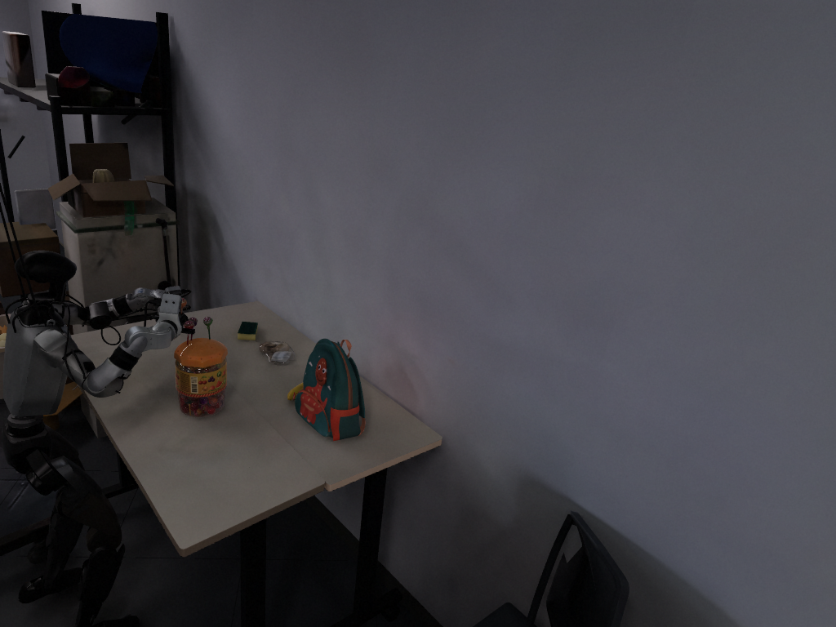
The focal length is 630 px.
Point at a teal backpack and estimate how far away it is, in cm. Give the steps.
Pixel: (336, 393)
Edges: (319, 340), (335, 440)
Apparent size = √((335 - 319)² + (440 - 340)²) = 101 px
Real size ≈ 30.6 cm
Depth = focal length × real size / apparent size = 630 × 30.6 / 101 = 190.9 cm
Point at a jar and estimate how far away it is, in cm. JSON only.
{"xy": [207, 381], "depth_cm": 188.2}
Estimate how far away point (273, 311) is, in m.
2.693
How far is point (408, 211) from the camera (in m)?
1.910
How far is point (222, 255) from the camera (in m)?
2.980
